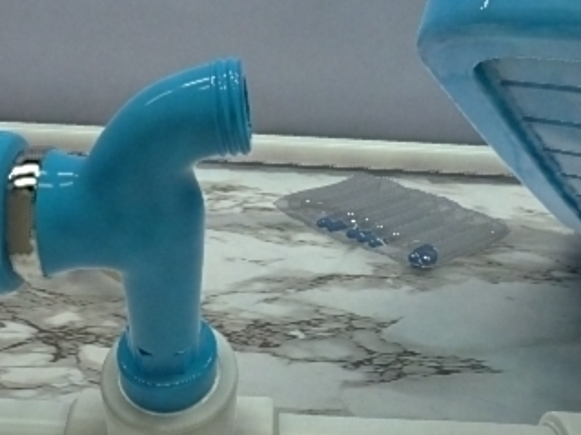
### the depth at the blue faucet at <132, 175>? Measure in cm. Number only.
13.9

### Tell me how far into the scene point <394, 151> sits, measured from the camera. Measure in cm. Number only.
60.2

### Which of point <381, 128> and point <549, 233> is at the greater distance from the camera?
point <381, 128>

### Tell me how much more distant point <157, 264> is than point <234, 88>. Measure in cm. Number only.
2.3

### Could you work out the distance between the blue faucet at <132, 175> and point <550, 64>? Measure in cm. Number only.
16.2

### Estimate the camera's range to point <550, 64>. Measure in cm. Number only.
23.6

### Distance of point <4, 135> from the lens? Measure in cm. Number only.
14.8

